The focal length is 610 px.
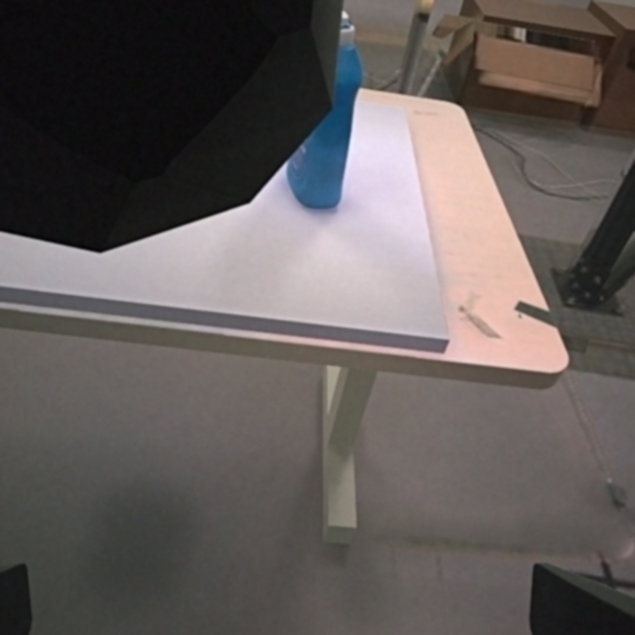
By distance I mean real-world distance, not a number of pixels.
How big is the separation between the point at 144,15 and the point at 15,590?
12.0cm

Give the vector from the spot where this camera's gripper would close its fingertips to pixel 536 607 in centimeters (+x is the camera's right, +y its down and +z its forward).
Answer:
(5.0, 0.1, -0.3)

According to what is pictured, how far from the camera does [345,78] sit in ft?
1.866

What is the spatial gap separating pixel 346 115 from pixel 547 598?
1.794 ft

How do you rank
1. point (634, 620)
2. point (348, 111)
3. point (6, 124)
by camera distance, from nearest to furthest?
point (6, 124), point (634, 620), point (348, 111)

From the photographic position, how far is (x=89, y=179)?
17 mm

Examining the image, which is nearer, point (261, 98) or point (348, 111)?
point (261, 98)

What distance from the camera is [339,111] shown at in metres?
0.591

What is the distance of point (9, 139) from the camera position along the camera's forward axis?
1.6 centimetres

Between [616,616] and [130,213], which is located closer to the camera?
[130,213]

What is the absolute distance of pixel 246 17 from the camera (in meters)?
0.026

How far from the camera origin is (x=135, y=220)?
0.019 metres

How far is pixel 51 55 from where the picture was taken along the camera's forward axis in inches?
1.00

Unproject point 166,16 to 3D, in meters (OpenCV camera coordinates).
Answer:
(-0.006, -0.013, 0.026)

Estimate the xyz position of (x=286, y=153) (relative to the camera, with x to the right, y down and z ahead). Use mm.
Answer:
(-1, -6, 22)

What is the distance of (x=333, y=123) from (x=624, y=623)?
565 millimetres

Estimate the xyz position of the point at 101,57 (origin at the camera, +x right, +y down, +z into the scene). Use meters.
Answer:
(-0.009, -0.011, 0.026)

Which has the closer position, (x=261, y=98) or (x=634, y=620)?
(x=261, y=98)

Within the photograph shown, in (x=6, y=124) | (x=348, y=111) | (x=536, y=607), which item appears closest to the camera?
(x=6, y=124)

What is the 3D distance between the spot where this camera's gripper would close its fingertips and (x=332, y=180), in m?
0.554

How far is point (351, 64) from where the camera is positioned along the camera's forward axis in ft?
1.876

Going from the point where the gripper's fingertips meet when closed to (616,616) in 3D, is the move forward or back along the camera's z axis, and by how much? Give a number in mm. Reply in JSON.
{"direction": "back", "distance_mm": 33}

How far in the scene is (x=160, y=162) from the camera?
24 millimetres
